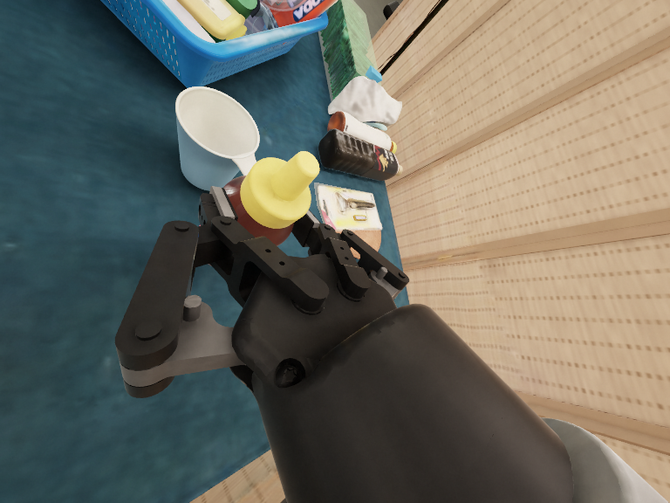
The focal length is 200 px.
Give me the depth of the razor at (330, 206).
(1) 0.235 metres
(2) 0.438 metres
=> 2
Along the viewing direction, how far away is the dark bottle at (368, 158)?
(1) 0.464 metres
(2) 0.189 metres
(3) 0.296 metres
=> 1
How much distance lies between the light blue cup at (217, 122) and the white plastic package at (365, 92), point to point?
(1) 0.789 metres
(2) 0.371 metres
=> 2
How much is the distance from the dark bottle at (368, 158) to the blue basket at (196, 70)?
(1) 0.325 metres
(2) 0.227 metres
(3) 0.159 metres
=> 1
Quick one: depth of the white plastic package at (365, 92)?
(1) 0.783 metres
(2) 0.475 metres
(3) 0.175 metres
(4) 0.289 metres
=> 2
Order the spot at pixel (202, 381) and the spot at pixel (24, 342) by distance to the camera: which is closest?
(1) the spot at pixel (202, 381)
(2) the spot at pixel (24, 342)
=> 2
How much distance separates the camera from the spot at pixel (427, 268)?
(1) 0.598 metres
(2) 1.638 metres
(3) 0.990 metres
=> 3
